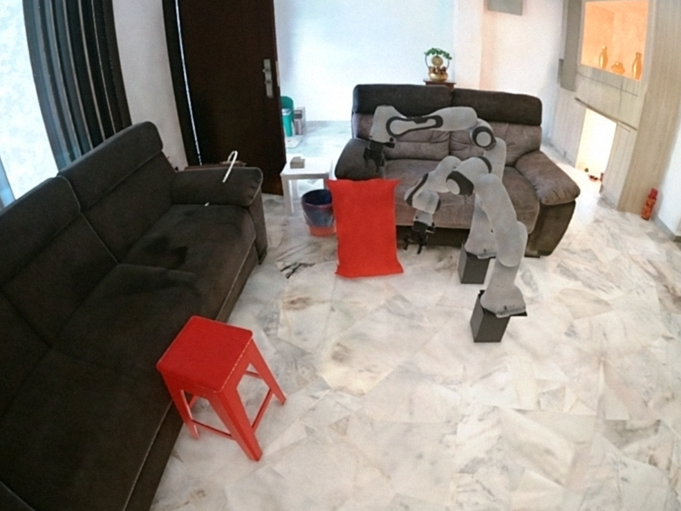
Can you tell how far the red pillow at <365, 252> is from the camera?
About 1.90 meters.
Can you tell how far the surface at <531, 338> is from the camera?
About 1.55 meters.
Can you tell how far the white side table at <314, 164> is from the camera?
About 2.56 meters.
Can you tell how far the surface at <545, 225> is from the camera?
About 1.91 meters.
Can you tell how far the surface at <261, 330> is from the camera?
About 1.69 meters.
